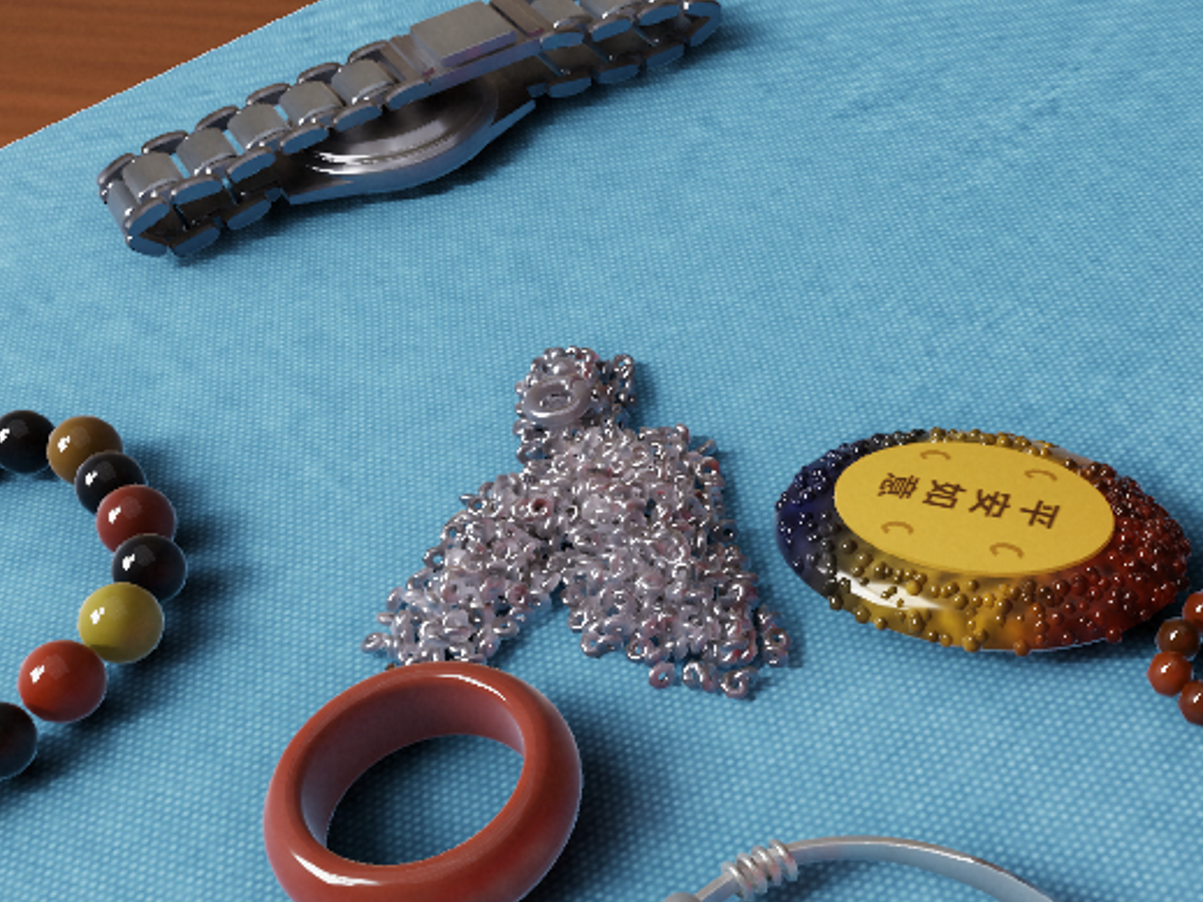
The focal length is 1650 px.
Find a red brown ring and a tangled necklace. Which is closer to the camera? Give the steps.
Red brown ring: at (480, 882), depth ≈ 13.9 cm
Tangled necklace: at (668, 566), depth ≈ 16.4 cm
Compare the depths: 13.9 < 16.4
Answer: red brown ring
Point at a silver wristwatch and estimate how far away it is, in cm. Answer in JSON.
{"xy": [439, 68], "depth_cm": 23.1}
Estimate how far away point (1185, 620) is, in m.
0.153
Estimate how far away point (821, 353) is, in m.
0.195
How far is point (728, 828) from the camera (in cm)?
14.8
